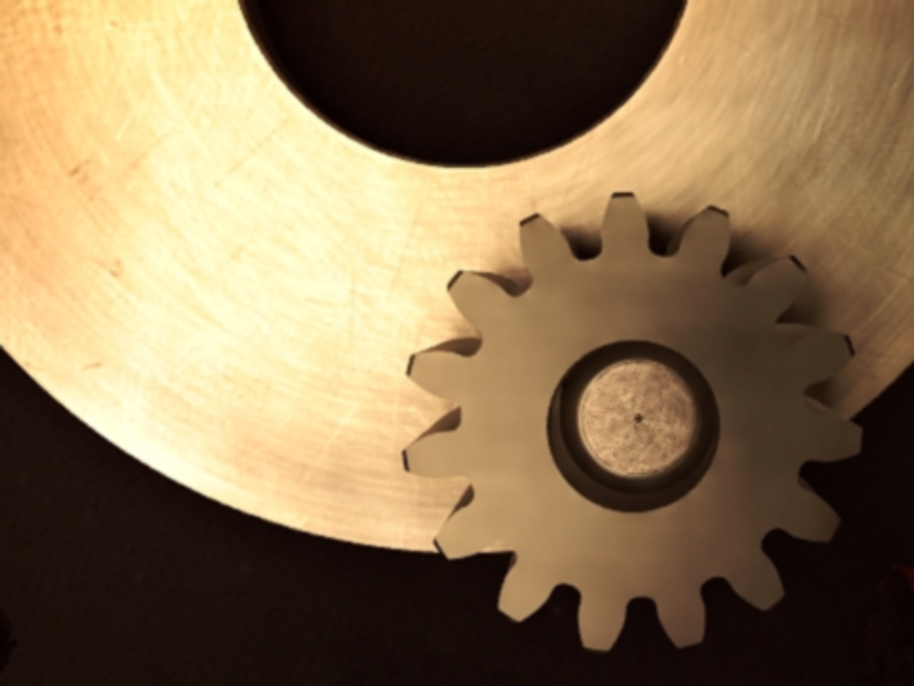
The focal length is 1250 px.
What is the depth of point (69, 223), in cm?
13.8
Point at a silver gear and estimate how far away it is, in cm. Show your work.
Location: (675, 296)
Endpoints: (424, 431), (835, 412)
Apparent size = √((835 - 424)² + (431 - 412)²) = 411 px
Physical size ≈ 3.8 cm
Distance from the camera = focal length × physical size / apparent size = 1250 × 3.8 / 411 = 11.6 cm
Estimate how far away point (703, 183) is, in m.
0.138
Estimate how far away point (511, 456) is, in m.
0.114
